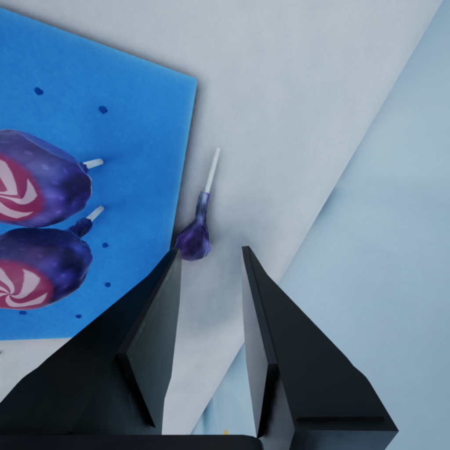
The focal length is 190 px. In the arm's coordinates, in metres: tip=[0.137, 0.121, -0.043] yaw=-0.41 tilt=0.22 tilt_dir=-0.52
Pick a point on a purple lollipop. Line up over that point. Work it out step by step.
Purple lollipop: at (195, 239)
Going straight down, the gripper lands at: (208, 249)
Gap right in the image ~ -0.009 m
Gap up in the image ~ 0.010 m
Image right, in the arm's axes = (cos(yaw), sin(yaw)) = (cos(-0.41), sin(-0.41)) = (0.917, -0.399)
Image up, in the arm's axes = (-sin(yaw), cos(yaw)) = (0.399, 0.917)
Move = gap right * image right + gap up * image up = -0.009 * (0.917, -0.399) + 0.010 * (0.399, 0.917) = (-0.004, 0.013) m
Goal = tip + move = (0.137, 0.121) + (-0.004, 0.013) = (0.133, 0.134) m
Length of the move = sqrt((-0.004)**2 + 0.013**2) = 0.014 m
Lined up before moving (within 0.02 m)? 0.014 < 0.02, so yes
